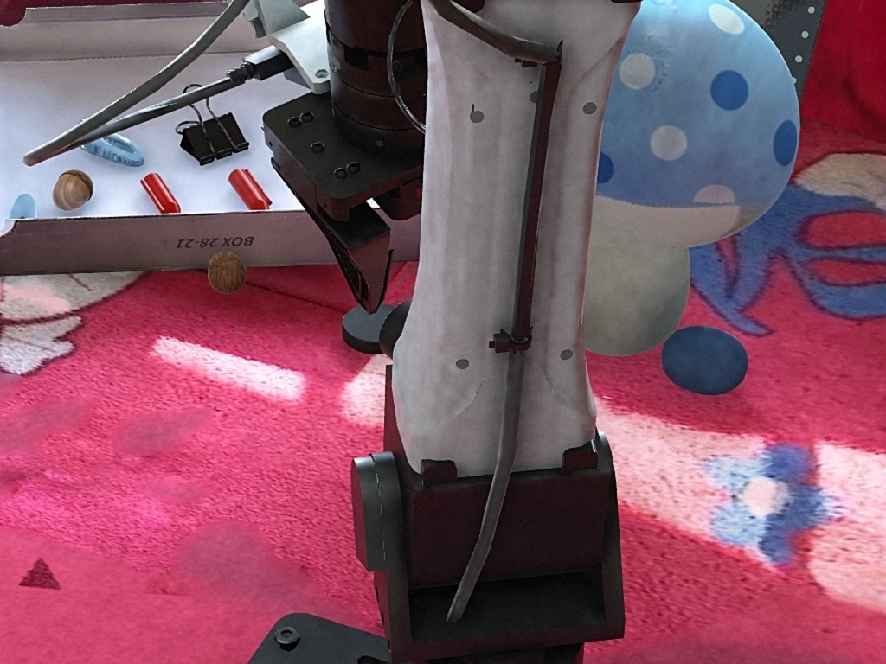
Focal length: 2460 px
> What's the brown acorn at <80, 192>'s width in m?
roughly 0.02 meters
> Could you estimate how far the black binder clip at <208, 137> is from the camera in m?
Estimated at 1.26 meters.
